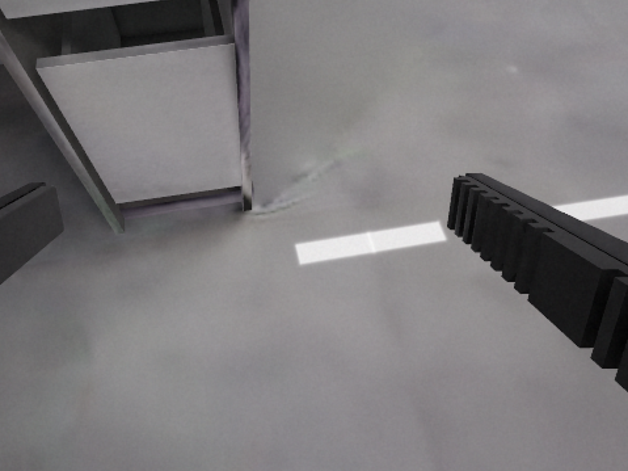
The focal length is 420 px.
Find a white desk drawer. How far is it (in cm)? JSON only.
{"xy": [165, 54], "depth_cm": 42.2}
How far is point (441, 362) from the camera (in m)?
0.605
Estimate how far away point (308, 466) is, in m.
0.543
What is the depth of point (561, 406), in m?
0.578
